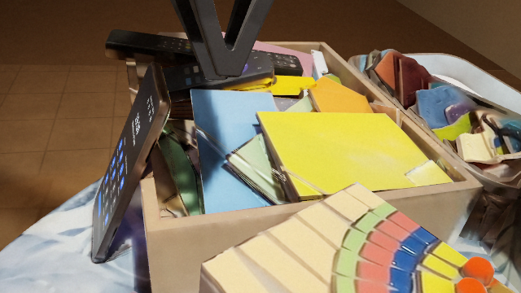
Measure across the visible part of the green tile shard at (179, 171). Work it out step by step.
Actual size: about 2.2 cm
Endpoints: (171, 175), (192, 166)
Size in pixels = sqrt((192 - 171)^2 + (175 - 166)^2) = 23 px
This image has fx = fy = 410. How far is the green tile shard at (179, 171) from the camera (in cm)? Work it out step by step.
Distance = focal length * actual size / size in pixels = 410 * 2.2 / 23 = 39.2 cm
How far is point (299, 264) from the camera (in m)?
0.16
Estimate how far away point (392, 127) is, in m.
0.43
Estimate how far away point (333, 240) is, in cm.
17.8
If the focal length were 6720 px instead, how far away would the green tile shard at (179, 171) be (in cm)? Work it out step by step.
Distance = focal length * actual size / size in pixels = 6720 * 2.2 / 23 = 642.8 cm
